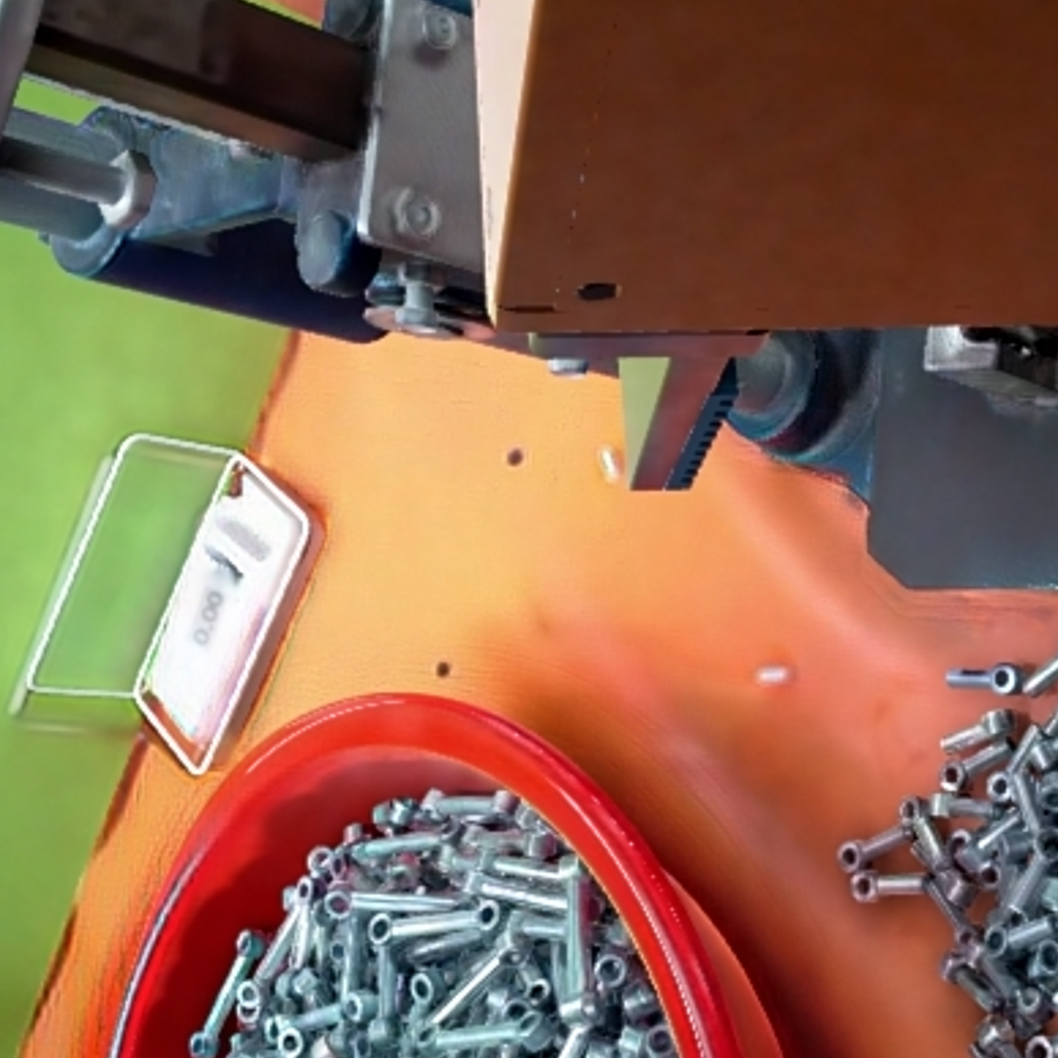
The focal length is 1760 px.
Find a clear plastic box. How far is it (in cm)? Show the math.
Location: (137, 516)
Endpoints: (135, 697), (240, 455)
Span in pixels = sqrt((240 - 135)^2 + (697 - 455)^2) = 264 px
Actual span ≈ 13.7 cm
Depth = focal length * actual span / span in pixels = 1760 * 13.7 / 264 = 91.3 cm
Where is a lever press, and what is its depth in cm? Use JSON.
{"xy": [369, 230], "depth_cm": 34.6}
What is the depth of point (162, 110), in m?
0.336
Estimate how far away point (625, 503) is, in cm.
69.7
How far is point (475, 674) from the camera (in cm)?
73.8
